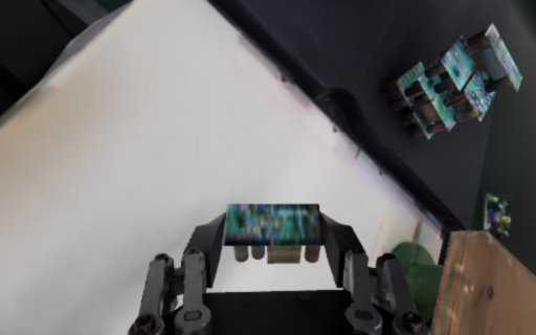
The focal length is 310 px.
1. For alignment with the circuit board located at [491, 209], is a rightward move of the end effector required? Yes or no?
Yes.
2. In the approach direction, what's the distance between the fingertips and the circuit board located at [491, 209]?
20.7 cm.
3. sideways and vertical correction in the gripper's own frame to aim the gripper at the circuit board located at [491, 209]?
30.9 cm to the right, 8.9 cm down.
